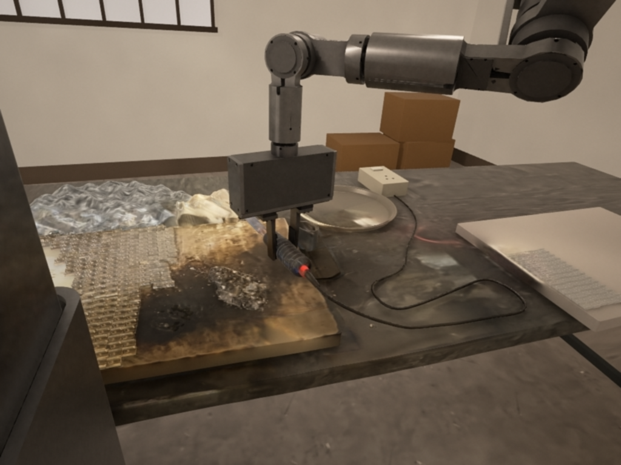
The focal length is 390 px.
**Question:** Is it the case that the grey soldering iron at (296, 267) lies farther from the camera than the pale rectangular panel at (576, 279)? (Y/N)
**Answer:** N

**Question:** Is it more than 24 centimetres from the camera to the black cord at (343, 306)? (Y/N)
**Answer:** Y

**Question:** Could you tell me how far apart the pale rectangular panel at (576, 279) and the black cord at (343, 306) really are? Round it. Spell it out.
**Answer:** forty-six centimetres

